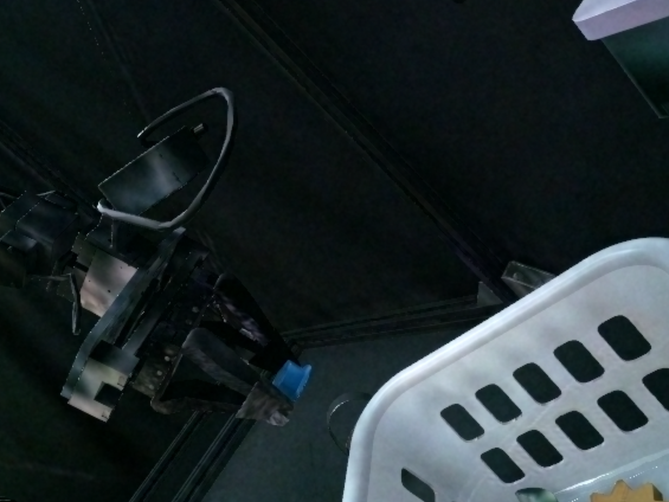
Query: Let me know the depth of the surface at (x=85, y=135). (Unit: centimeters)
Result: 75.1
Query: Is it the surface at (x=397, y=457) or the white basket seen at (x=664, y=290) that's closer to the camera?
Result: white basket seen at (x=664, y=290)
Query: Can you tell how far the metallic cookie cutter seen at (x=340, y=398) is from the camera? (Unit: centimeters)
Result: 47.0
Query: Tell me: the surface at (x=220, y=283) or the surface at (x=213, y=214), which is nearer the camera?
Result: surface at (x=220, y=283)
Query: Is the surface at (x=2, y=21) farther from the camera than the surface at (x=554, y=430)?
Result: Yes.
